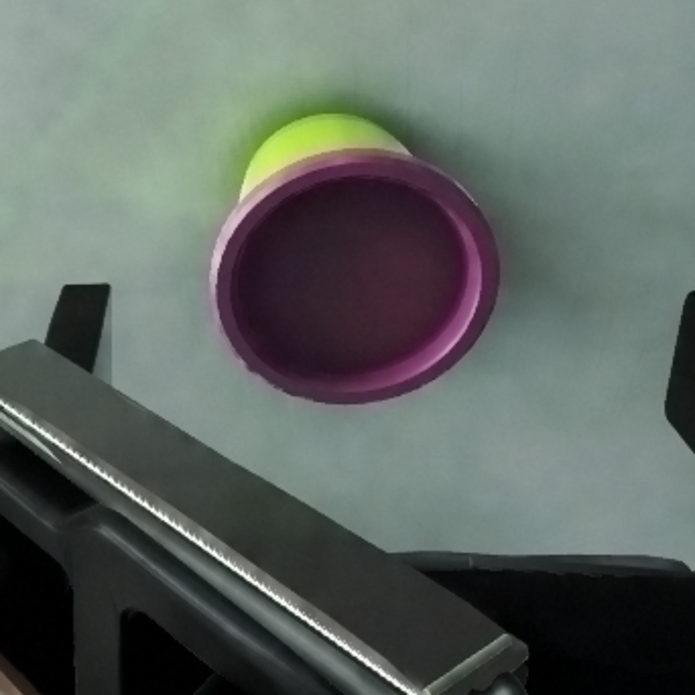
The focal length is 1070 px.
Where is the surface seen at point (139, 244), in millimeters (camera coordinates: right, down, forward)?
(-47, -23, 235)

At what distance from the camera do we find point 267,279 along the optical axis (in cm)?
19.1

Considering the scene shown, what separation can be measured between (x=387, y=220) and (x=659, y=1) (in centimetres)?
8.6

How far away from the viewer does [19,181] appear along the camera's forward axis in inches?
8.83

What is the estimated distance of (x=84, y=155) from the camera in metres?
0.22

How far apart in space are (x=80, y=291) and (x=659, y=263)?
0.506 ft

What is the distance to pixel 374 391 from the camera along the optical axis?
0.20 meters

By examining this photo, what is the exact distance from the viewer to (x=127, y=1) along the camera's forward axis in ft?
0.69

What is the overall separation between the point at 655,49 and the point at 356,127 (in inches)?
2.70

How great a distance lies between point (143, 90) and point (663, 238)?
4.82 inches

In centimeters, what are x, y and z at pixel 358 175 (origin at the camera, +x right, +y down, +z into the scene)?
(0.2, -2.9, 18.0)

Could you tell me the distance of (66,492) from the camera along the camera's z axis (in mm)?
100

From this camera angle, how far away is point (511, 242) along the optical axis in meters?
0.25

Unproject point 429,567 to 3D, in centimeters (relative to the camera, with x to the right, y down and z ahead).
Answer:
(0.7, 2.0, 10.1)

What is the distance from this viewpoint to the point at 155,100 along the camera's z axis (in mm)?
221

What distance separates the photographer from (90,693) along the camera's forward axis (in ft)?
0.33
